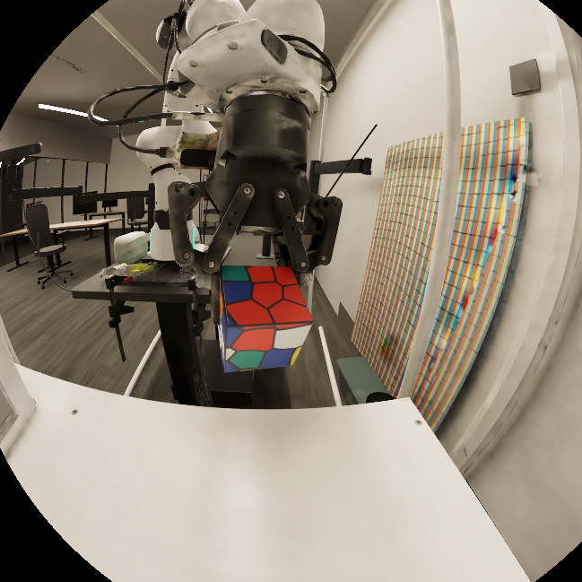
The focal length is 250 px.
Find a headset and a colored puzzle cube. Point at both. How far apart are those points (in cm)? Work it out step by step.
Headset: at (126, 244), depth ≈ 61.1 cm
Colored puzzle cube: at (278, 317), depth ≈ 15.3 cm
Difference in the image plane ≈ 62.2 cm
Depth difference = 61.1 − 15.3 = 45.8 cm
Total distance = √(difference in the image plane² + depth difference²) = √(62.2² + 45.8²) = 77.2 cm
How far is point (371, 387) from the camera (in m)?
1.144
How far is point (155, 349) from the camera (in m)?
1.430
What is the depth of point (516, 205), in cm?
52.9
